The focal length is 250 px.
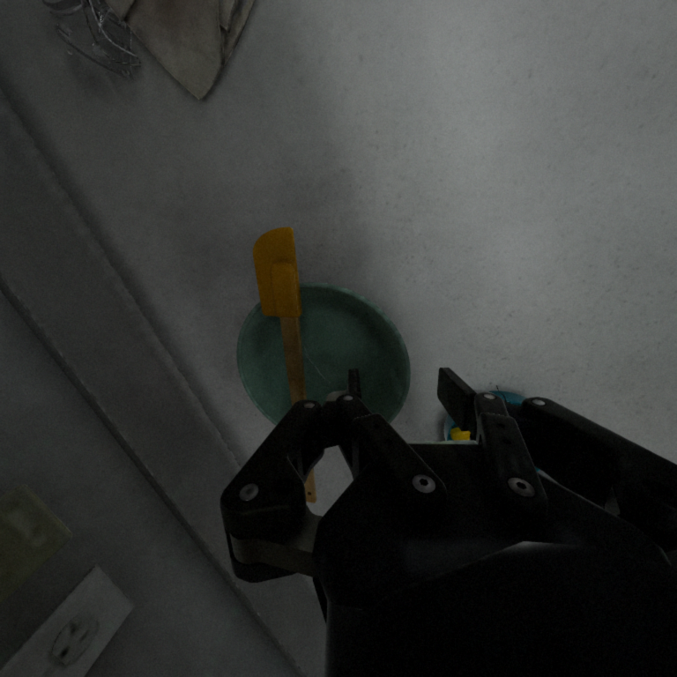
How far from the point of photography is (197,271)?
0.32 meters

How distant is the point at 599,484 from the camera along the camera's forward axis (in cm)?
9.3

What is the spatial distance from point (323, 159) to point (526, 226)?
0.674 feet

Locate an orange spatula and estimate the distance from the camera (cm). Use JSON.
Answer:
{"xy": [271, 249], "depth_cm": 19.8}

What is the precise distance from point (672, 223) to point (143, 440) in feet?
1.94

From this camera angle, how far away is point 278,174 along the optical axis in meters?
0.26

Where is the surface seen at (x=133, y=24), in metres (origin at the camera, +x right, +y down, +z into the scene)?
(-0.192, -0.294, 0.235)

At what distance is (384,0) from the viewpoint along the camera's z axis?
204 mm

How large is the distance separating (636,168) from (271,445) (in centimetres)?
34.5

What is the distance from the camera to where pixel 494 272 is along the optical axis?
0.26 m

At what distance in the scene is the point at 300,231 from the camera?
27.9 cm

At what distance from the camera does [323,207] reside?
26.6 cm

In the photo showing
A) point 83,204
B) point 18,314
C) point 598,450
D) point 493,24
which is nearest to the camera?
point 598,450

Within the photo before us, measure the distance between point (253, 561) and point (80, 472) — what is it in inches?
13.25

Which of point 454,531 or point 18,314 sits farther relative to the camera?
point 18,314

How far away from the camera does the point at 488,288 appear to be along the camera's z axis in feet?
0.86

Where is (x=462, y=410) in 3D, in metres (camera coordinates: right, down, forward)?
(0.064, 0.037, 0.131)

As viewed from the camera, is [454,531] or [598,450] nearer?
[454,531]
